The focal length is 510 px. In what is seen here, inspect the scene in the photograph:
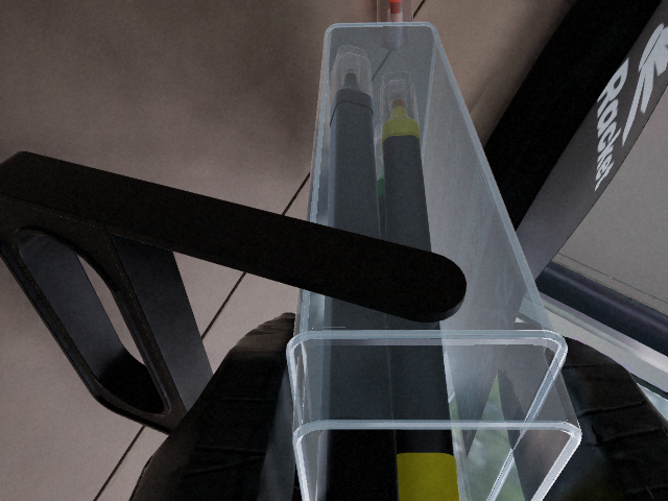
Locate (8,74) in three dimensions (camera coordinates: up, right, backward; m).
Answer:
(0.037, -0.069, -0.108)

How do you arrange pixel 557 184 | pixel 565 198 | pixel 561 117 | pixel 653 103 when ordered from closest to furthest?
pixel 561 117 → pixel 557 184 → pixel 565 198 → pixel 653 103

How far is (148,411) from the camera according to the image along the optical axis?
0.137 metres

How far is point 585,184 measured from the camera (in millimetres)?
365

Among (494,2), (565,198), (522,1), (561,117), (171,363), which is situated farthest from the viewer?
(565,198)

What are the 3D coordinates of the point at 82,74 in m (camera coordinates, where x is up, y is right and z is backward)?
(0.041, -0.059, -0.120)

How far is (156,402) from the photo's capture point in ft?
0.456

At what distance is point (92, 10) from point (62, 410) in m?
0.120

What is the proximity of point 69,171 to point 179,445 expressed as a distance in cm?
5.7

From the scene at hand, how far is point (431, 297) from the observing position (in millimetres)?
70

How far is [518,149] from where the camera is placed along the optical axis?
11.47 inches

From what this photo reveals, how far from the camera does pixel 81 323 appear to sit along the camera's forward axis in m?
0.125

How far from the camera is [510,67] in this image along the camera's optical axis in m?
0.289

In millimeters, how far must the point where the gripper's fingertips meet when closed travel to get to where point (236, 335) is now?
125

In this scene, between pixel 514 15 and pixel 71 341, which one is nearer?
pixel 71 341

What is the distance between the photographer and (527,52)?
11.68 inches

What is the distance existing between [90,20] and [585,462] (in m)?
0.127

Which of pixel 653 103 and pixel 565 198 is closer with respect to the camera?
pixel 565 198

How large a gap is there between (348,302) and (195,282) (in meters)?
0.120

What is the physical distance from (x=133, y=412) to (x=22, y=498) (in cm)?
6.3

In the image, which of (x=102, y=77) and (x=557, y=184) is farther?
(x=557, y=184)

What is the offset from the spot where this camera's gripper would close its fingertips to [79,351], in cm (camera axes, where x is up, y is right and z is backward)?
(-0.7, -7.6, -2.3)

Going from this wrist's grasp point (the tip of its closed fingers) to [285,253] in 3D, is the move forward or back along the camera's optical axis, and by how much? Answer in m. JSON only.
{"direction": "back", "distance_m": 0.027}

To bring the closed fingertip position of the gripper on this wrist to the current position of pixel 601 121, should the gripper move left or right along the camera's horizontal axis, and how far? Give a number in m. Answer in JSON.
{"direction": "right", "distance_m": 0.149}

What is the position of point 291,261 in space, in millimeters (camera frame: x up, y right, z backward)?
(-2, -6, -76)

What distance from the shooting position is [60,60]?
4.51 inches

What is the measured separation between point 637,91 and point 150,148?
1.076ft
